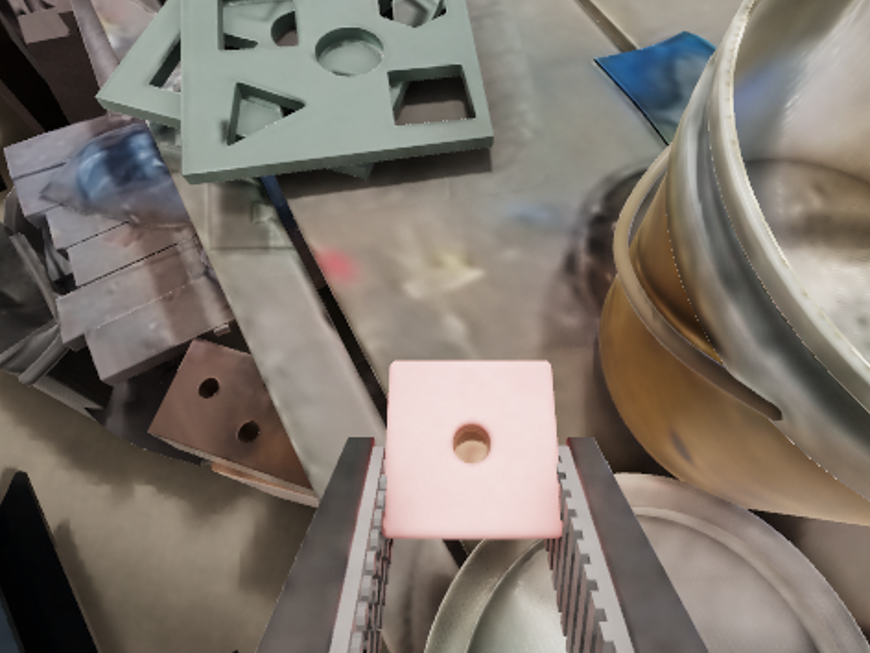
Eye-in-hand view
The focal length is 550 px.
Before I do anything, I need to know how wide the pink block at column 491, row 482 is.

2.9 cm

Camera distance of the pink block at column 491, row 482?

9.1 cm

